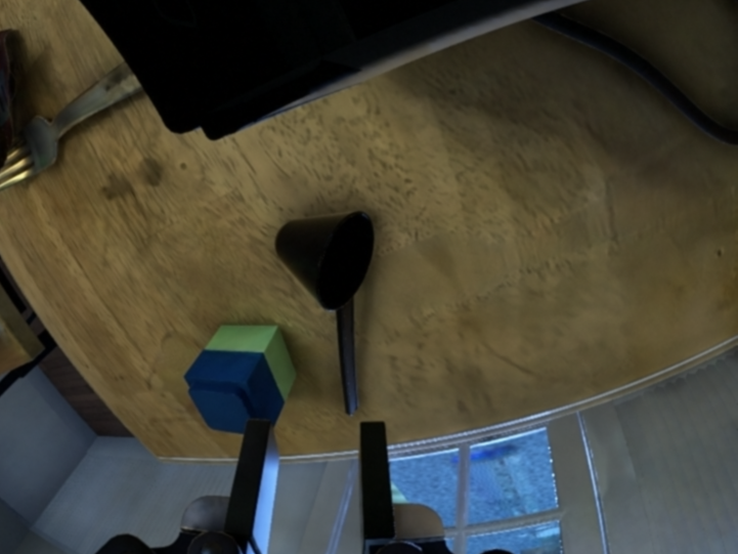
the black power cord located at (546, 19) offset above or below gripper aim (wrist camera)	11.8 cm up
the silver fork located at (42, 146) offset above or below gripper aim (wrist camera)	7.1 cm up
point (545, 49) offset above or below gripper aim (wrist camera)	10.9 cm up
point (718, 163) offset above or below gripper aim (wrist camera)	8.1 cm up
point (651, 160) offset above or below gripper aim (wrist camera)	7.7 cm up
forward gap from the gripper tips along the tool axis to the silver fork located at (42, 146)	9.9 cm
